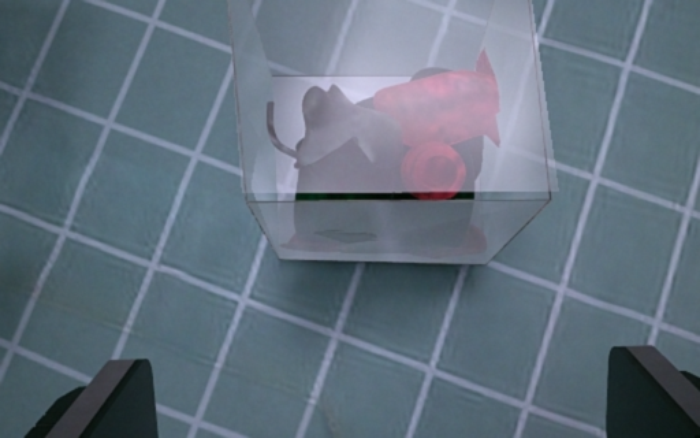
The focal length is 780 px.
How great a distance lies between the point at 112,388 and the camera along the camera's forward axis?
12.9 cm

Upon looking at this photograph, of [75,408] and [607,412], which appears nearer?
[75,408]

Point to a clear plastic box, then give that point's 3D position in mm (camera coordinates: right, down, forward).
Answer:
(465, 69), at (30, -39, 200)

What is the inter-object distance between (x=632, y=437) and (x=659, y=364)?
0.53 inches

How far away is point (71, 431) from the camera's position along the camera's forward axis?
11.4 cm

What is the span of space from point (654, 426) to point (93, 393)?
90mm

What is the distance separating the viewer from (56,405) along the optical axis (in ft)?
0.435

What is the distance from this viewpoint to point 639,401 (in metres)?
0.129

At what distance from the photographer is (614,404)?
0.142 metres

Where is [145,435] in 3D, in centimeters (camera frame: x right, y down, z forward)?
(-3.7, 3.9, 14.1)

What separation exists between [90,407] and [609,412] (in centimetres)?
9.2

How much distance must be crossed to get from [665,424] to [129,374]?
0.088 meters

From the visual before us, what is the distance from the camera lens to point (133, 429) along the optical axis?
0.133 m

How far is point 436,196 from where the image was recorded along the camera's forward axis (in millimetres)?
238

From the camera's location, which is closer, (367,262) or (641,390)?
(641,390)

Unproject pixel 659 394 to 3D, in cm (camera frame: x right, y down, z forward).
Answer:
(4.8, 2.7, 12.0)

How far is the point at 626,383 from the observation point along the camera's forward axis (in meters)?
0.135
